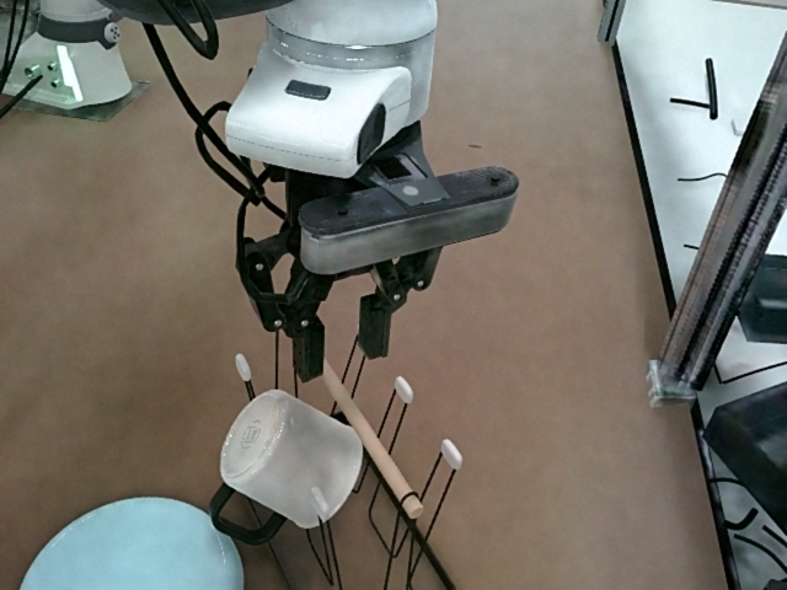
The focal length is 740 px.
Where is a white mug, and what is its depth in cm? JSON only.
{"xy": [260, 466], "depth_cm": 55.4}
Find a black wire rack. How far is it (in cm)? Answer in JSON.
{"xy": [396, 557], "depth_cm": 66.6}
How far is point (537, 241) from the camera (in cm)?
108.8
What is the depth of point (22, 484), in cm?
69.8
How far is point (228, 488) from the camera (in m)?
0.586
